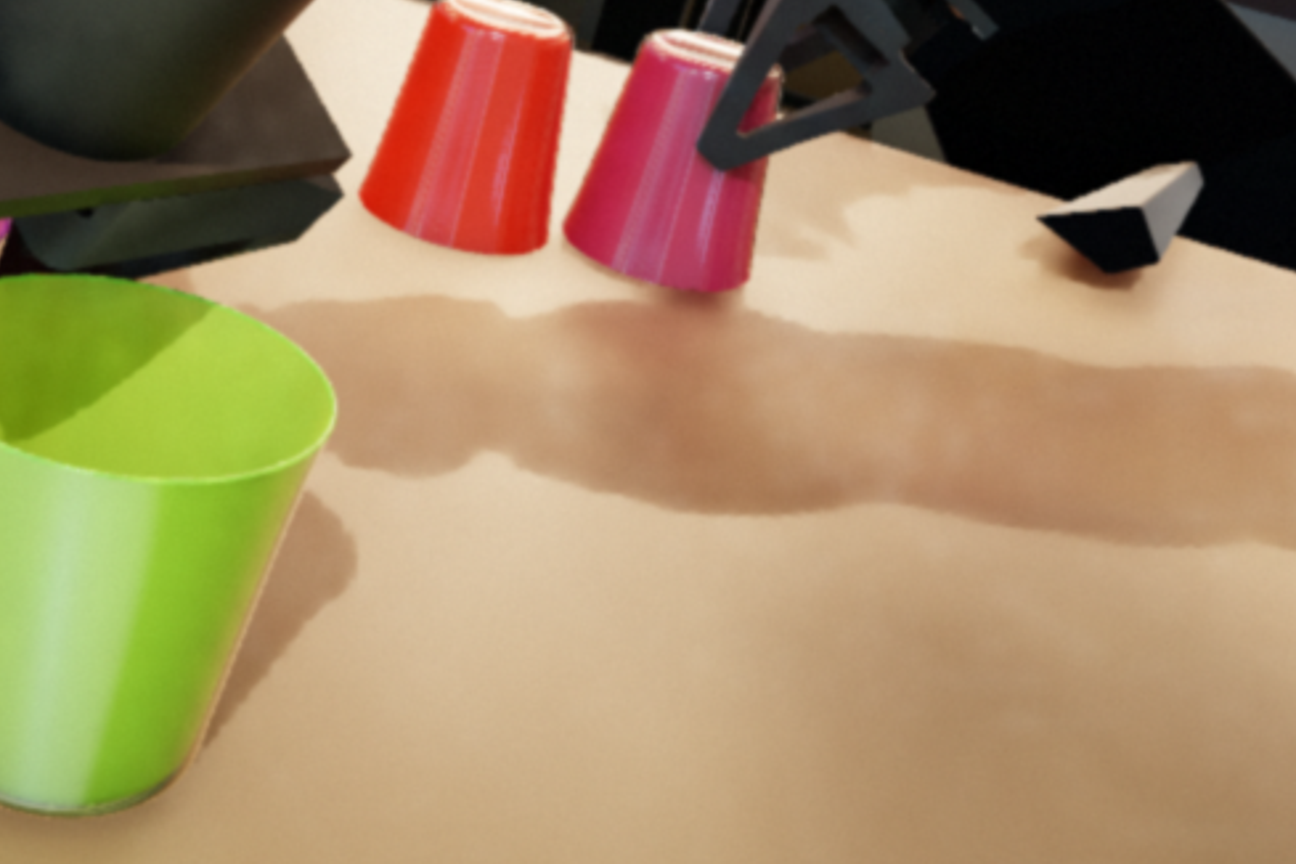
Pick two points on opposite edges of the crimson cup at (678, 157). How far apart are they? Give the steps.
Physical size: about 9.9 cm
Edge pixels: (648, 280), (709, 34)
Size in the image = sqrt((709 - 648)^2 + (280 - 34)^2) = 253 px
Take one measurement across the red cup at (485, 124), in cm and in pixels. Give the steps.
Physical size: about 6.3 cm
Edge pixels: (395, 102), (559, 143)
Size in the image = sqrt((559 - 395)^2 + (143 - 102)^2) = 169 px
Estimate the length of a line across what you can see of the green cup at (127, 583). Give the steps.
Physical size: about 10.0 cm
Edge pixels: (112, 278), (138, 805)
Size in the image = sqrt((138 - 112)^2 + (805 - 278)^2) = 528 px
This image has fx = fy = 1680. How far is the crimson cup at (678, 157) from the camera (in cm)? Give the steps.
Depth = focal length * physical size / size in the image = 1680 * 9.9 / 253 = 65.7 cm
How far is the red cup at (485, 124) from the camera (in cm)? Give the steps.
Depth = focal length * physical size / size in the image = 1680 * 6.3 / 169 = 62.6 cm
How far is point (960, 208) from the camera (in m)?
0.85
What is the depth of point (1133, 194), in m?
0.81
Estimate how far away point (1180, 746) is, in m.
0.43
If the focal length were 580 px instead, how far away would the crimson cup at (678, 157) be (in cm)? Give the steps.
Depth = focal length * physical size / size in the image = 580 * 9.9 / 253 = 22.7 cm
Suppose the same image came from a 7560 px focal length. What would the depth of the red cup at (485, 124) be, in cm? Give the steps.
Depth = focal length * physical size / size in the image = 7560 * 6.3 / 169 = 281.8 cm
